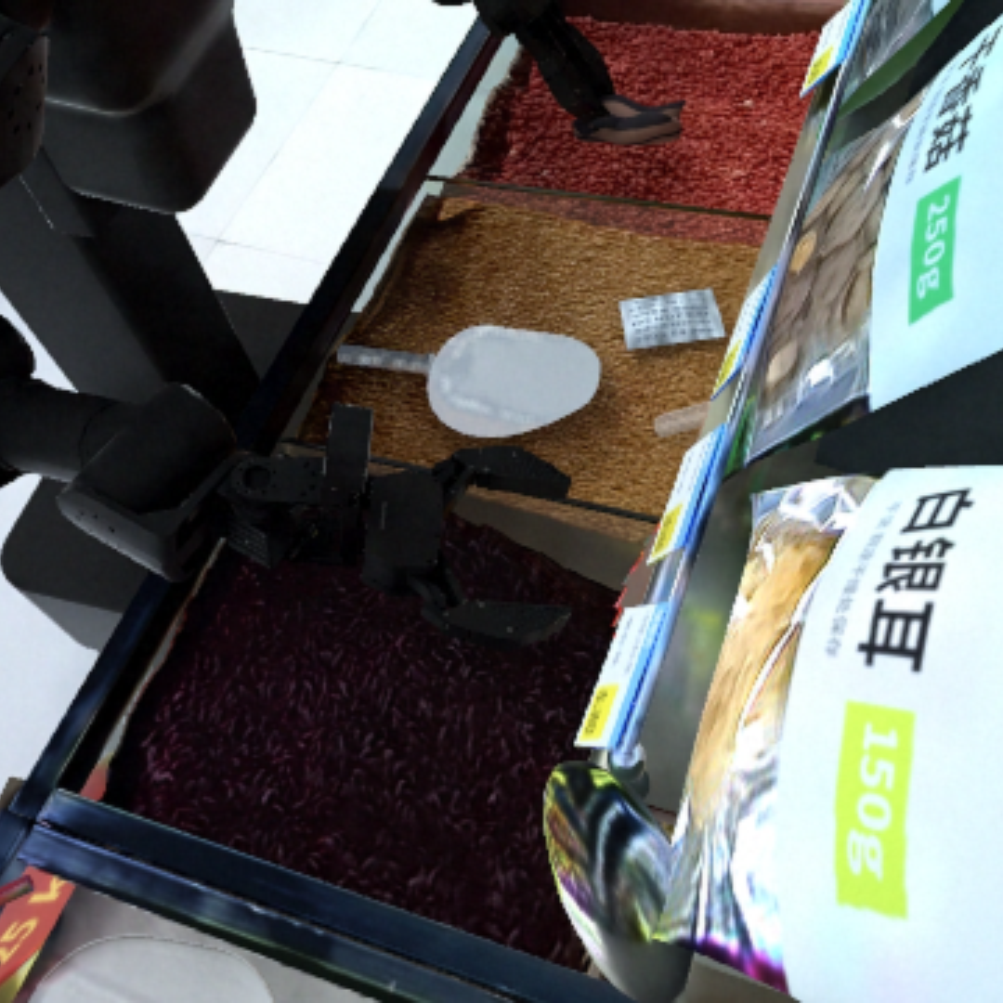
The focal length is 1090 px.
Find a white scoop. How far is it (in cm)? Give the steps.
Position in the image: (519, 371)
Endpoints: (468, 328), (468, 433)
Size in pixels = 433 - 328 = 105 px
Real size ≈ 10.8 cm
Distance from the camera = focal length * real size / size in pixels = 1090 * 10.8 / 105 = 112.1 cm
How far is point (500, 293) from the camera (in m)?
1.200
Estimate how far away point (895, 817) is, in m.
0.320
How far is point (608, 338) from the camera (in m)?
1.140
